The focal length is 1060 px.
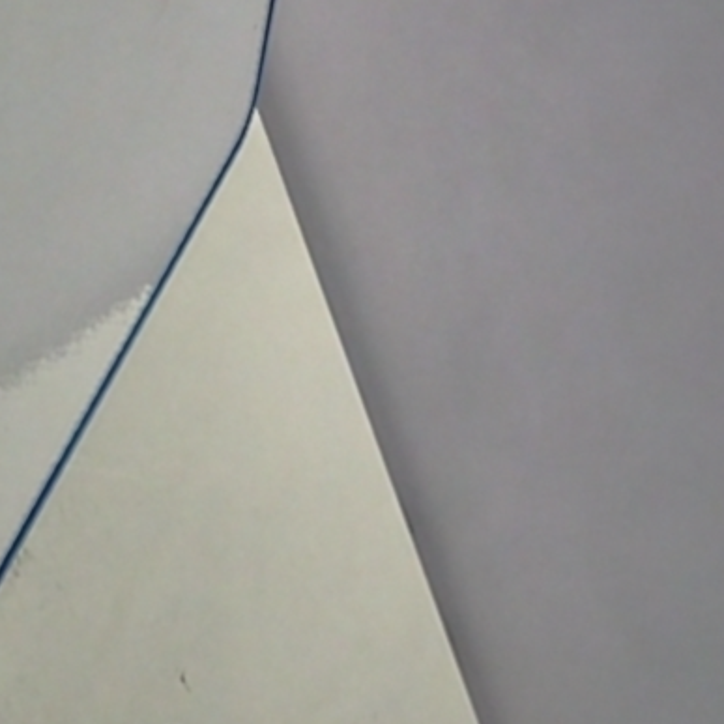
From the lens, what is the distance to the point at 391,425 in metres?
0.65

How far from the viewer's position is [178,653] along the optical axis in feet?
1.57

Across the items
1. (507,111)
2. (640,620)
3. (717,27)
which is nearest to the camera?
(717,27)

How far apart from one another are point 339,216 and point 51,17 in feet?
1.47

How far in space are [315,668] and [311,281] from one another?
0.705ft

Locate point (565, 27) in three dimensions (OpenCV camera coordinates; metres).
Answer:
(0.107, -0.175, 0.535)

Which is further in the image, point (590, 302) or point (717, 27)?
point (590, 302)

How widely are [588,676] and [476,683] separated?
7.6cm

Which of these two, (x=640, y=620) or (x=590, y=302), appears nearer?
(x=590, y=302)

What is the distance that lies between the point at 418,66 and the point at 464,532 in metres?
0.28

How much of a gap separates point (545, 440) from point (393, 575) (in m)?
0.12

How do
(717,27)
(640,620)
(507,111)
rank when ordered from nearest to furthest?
(717,27), (507,111), (640,620)

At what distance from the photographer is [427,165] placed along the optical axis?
0.59 metres

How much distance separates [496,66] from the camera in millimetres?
558

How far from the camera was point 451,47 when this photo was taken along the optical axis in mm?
567

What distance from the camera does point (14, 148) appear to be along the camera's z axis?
0.628 feet

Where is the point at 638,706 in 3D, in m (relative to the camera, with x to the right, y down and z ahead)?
(0.163, 0.200, 0.627)

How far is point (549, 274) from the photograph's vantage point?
57.8cm

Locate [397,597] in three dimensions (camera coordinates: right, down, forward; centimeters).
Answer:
(2.2, 13.5, 62.7)

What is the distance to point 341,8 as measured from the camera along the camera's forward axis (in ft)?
1.94

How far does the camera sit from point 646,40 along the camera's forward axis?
1.697 ft

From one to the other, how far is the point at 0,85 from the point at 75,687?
30.9 centimetres
